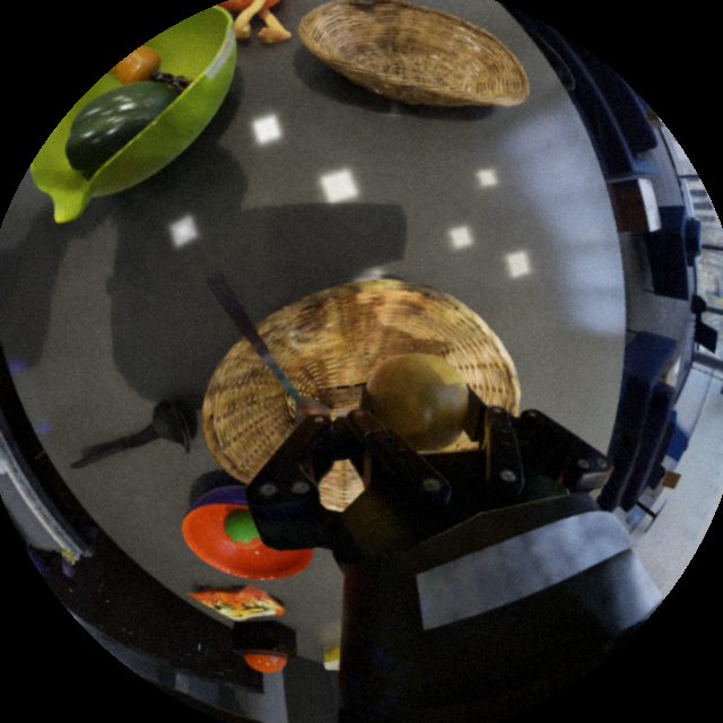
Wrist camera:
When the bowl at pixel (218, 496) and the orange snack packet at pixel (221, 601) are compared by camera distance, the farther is the orange snack packet.
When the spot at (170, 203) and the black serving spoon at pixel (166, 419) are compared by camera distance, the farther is the black serving spoon at pixel (166, 419).
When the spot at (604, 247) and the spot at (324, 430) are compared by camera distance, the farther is the spot at (604, 247).
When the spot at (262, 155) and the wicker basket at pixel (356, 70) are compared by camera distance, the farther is the spot at (262, 155).
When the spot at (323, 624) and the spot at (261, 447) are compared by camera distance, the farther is the spot at (323, 624).
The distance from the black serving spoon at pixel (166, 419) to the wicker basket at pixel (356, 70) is 33.0 cm.
